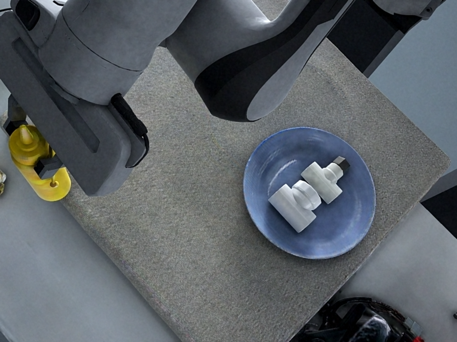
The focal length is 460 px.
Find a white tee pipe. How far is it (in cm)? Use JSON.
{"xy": [302, 195], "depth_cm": 64.3}
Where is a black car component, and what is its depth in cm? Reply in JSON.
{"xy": [364, 325], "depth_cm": 63.7}
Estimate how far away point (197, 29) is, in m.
0.415
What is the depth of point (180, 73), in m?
0.728
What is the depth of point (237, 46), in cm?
40.2
